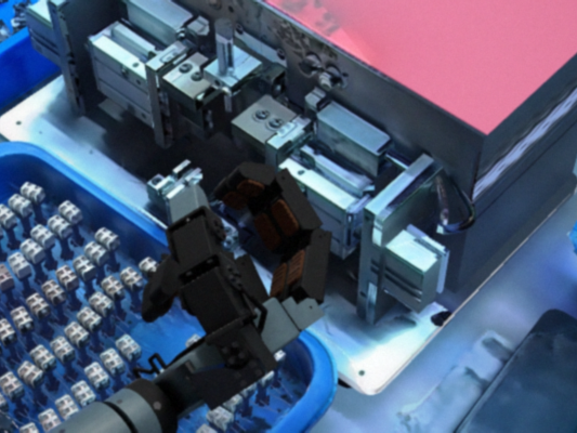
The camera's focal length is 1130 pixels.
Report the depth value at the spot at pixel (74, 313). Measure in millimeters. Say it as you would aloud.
nine hundred forty-nine millimetres
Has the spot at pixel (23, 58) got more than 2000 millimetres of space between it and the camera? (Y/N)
N
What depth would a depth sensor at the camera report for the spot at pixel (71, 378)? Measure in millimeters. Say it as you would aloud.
nine hundred six millimetres
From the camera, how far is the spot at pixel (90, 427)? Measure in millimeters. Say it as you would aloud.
six hundred fifty millimetres
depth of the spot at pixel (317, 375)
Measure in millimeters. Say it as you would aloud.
eight hundred thirty-eight millimetres
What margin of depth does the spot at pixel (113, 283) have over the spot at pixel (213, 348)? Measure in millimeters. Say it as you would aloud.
two hundred thirty-nine millimetres
